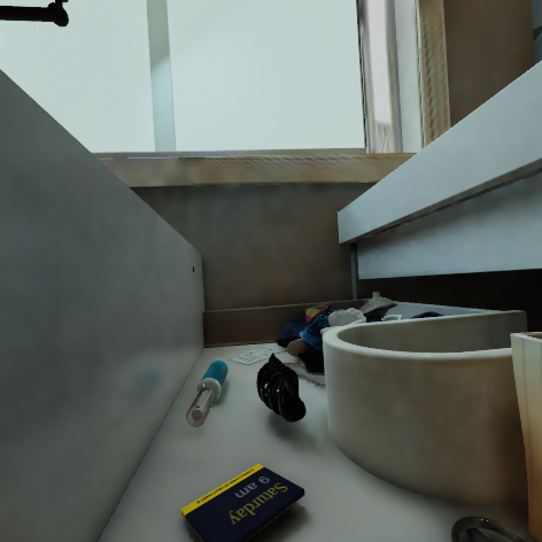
Out of pixel (343, 371) and pixel (443, 98), closest to the camera is pixel (343, 371).
Comparing pixel (18, 262) with pixel (69, 264), the nearer to the camera is pixel (18, 262).
Relative to the camera, pixel (489, 484) sits at a depth of 12.3cm.
